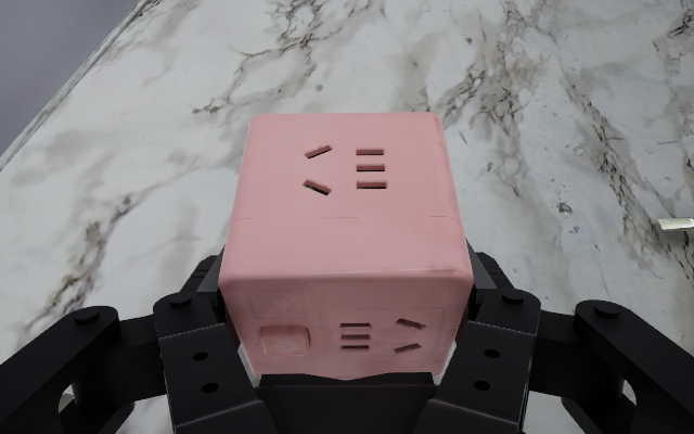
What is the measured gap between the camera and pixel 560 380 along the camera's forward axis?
0.347ft

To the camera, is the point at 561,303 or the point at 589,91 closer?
the point at 561,303

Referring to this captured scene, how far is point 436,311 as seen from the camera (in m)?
0.12

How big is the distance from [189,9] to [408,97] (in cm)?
16.1

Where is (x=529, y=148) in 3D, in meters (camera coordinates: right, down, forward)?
(0.102, -0.038, 0.270)

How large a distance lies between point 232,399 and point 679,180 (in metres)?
0.28

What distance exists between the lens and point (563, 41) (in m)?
0.32

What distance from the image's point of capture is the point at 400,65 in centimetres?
30.1

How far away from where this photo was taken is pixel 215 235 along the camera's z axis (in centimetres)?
23.7

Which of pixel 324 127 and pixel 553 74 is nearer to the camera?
pixel 324 127

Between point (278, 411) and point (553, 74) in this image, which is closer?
point (278, 411)

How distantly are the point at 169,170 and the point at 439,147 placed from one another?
0.555 ft

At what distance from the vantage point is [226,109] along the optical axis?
0.28m

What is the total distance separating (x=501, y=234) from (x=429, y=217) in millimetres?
135

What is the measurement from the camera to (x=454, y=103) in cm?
28.6

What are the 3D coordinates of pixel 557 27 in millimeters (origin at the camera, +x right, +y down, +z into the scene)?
(140, -126, 324)

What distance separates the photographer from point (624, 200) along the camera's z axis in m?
0.25

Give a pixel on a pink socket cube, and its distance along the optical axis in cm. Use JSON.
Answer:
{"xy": [313, 263], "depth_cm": 11.0}
